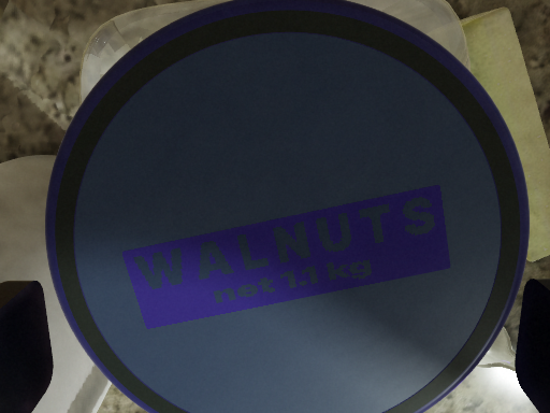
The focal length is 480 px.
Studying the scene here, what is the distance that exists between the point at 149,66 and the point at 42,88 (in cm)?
20.3

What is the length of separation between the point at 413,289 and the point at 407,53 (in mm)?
54

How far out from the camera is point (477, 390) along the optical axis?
325mm

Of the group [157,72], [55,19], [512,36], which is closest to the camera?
[157,72]

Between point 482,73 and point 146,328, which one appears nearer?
point 146,328

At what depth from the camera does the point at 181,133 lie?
105 millimetres

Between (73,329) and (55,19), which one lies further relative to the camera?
(55,19)

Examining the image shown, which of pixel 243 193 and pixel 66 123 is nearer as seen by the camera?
pixel 243 193

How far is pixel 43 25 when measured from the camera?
26.1 cm

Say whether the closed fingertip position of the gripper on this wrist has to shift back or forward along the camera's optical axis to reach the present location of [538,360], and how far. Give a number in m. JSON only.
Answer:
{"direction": "back", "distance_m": 0.019}

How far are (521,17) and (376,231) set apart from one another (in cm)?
21.5

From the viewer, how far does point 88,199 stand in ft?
0.357

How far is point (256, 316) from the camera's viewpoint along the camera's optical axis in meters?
0.117

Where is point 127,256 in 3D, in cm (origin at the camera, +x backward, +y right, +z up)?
(-11.2, -3.4, -1.2)

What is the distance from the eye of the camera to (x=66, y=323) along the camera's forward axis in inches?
6.96

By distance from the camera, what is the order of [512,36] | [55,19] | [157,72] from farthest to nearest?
[55,19] → [512,36] → [157,72]

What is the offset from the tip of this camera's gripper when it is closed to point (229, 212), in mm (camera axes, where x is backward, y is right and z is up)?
(-8, -12, 17)

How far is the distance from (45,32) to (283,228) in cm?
22.1

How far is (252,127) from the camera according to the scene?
0.104m

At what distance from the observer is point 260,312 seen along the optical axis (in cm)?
11.7

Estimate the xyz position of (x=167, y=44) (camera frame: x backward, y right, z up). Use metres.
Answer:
(-0.100, -0.022, 0.033)

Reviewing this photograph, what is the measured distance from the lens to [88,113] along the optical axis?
0.103m

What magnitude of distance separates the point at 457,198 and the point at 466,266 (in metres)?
0.017

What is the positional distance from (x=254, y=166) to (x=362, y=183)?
0.025m

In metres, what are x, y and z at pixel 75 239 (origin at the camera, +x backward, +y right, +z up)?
(-0.111, -0.046, -0.008)

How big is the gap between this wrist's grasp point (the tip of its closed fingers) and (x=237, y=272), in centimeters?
1.6

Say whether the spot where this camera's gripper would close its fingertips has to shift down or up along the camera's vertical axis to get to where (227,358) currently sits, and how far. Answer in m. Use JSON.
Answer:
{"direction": "down", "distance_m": 0.019}
